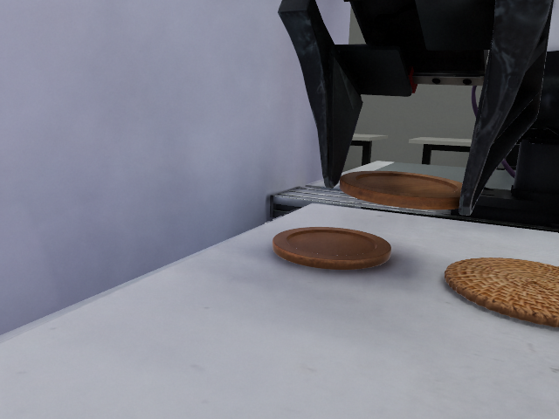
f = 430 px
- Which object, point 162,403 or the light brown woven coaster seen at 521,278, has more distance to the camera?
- the light brown woven coaster seen at 521,278
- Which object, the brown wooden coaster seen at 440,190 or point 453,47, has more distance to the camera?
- the brown wooden coaster seen at 440,190
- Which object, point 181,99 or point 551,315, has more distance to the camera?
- point 181,99
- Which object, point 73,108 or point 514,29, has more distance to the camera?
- point 73,108
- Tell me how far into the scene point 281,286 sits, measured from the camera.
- 0.261 meters
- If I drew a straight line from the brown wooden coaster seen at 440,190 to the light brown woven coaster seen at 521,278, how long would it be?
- 0.073 meters
